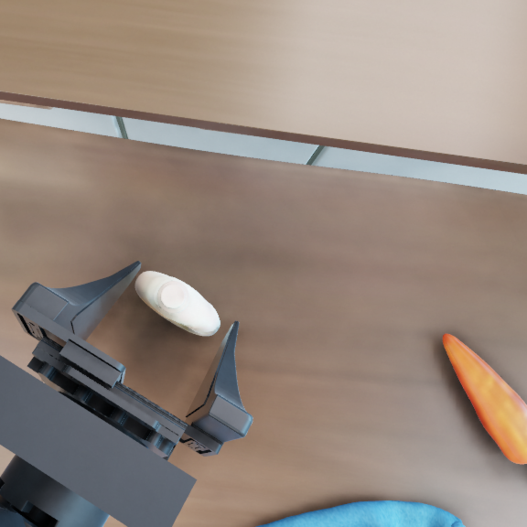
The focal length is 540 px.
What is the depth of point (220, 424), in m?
0.255
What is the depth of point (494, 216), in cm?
40.8
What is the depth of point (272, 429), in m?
0.386
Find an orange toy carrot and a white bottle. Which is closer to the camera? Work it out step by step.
Orange toy carrot: pixel (510, 433), depth ≈ 36.7 cm
White bottle: pixel (203, 318), depth ≈ 32.7 cm
Comparison: 32.7 < 36.7
Closer: white bottle
